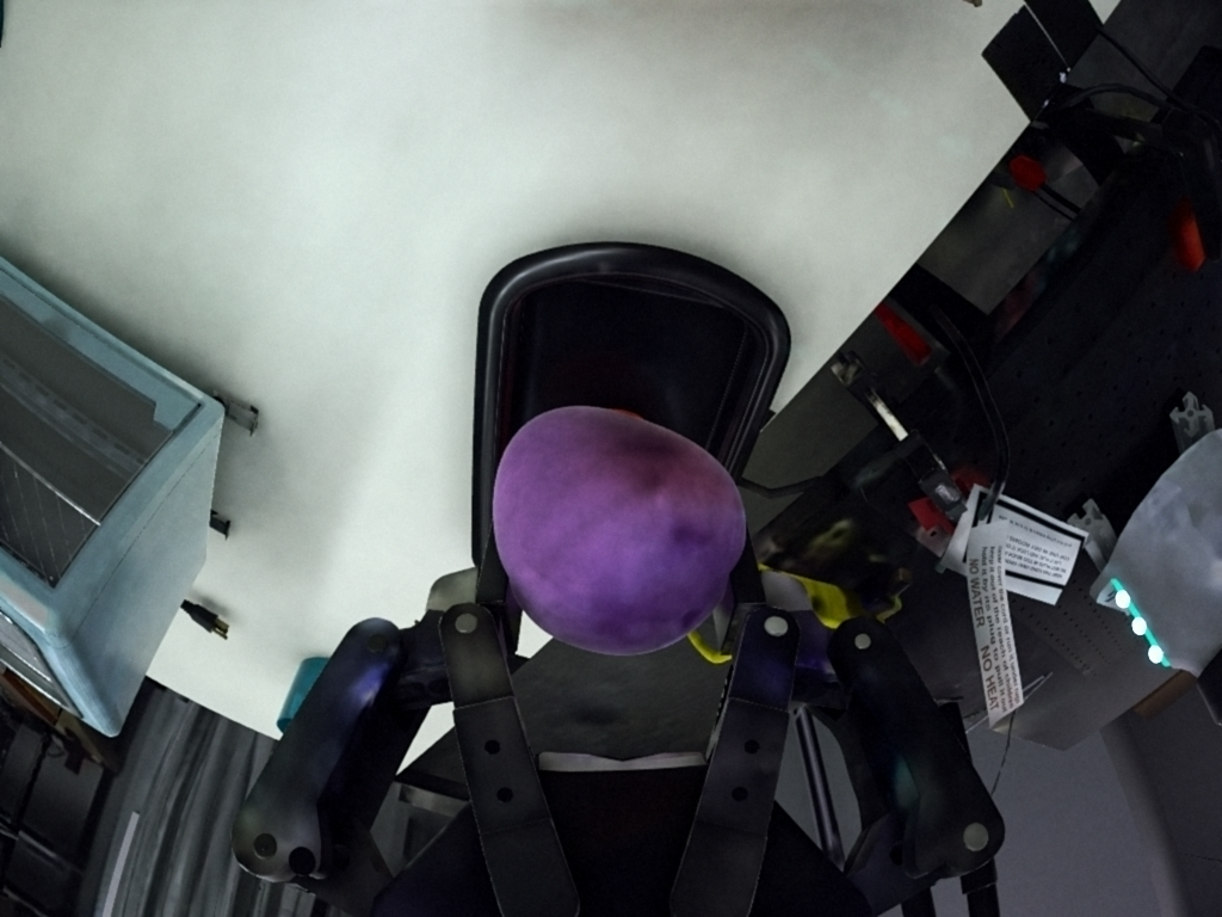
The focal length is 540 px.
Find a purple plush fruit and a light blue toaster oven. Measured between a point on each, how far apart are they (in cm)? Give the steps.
Purple plush fruit: at (582, 543), depth ≈ 10.6 cm
Light blue toaster oven: at (61, 370), depth ≈ 19.0 cm
Offset in the image plane ≈ 31.9 cm
Depth offset = 19.0 - 10.6 = 8.4 cm
Straight-line distance = sqrt(offset in the image plane^2 + depth offset^2) = sqrt(31.9^2 + 8.4^2) = 33.0 cm
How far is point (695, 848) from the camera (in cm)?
6.3
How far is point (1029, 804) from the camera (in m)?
1.054
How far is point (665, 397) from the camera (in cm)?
30.2
